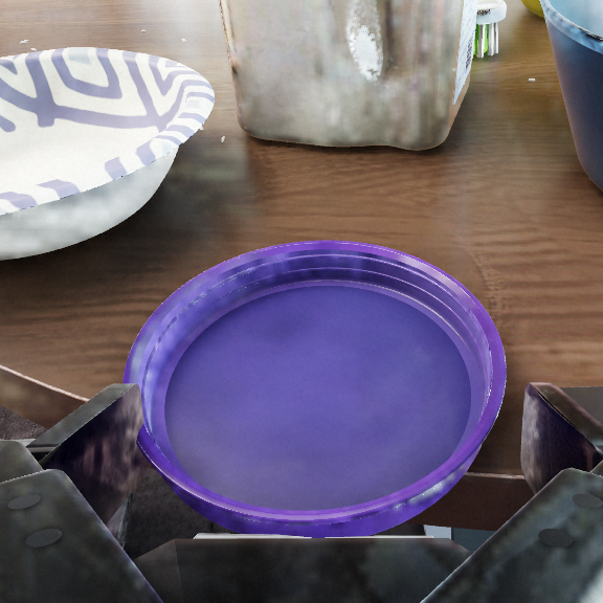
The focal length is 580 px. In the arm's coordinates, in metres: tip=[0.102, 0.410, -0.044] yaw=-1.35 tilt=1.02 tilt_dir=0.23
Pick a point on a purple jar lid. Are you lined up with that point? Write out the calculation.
Purple jar lid: pixel (351, 376)
Going straight down, the gripper lands at: (335, 415)
Offset right in the picture ≈ 0.004 m
Offset up in the picture ≈ 0.012 m
Picture right, in the arm's axes = (cos(yaw), sin(yaw)) = (cos(-1.35), sin(-1.35)) = (0.219, -0.976)
Picture up, in the arm's axes = (-sin(yaw), cos(yaw)) = (0.976, 0.219)
Move = offset right · picture right + offset up · picture up = 0.004 · (0.219, -0.976) + 0.012 · (0.976, 0.219) = (0.013, -0.001) m
Target = tip + move = (0.102, 0.410) + (0.013, -0.001) = (0.115, 0.409) m
Length of the move = √(0.013² + (-0.001)²) = 0.013 m
Lined up (within 0.02 m)? 0.013 < 0.02, so yes
